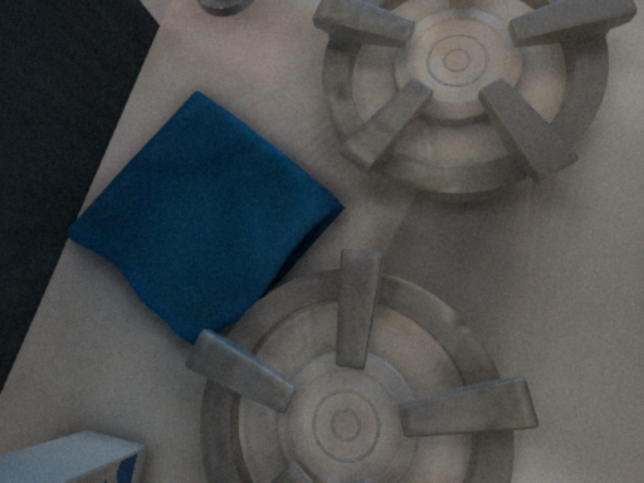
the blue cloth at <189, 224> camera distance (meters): 0.209
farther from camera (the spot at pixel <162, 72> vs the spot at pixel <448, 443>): spot at pixel <162, 72>
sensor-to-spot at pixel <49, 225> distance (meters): 0.230
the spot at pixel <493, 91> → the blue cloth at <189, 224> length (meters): 0.152
